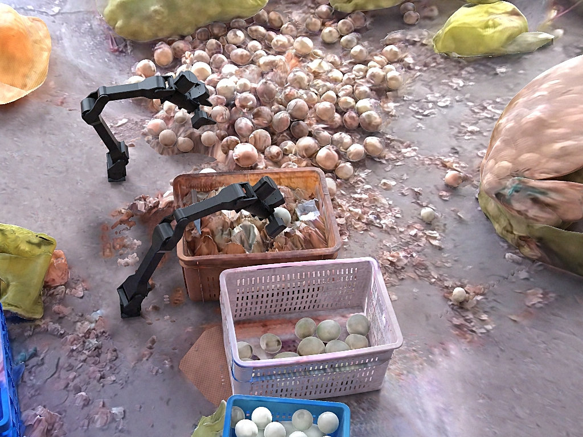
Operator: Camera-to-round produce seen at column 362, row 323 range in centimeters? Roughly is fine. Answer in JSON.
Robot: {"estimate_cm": 312}
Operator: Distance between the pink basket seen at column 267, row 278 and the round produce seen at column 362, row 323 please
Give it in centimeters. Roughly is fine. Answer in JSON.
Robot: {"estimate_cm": 37}
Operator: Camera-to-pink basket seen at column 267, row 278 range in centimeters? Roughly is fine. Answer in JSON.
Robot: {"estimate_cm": 301}
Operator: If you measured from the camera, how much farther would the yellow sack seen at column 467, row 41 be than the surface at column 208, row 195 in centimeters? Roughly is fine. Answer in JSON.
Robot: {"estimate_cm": 89}
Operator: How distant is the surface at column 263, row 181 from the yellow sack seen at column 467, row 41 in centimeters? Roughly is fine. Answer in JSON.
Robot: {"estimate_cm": 162}
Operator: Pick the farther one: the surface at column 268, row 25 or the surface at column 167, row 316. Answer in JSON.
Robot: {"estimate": "surface at column 268, row 25"}
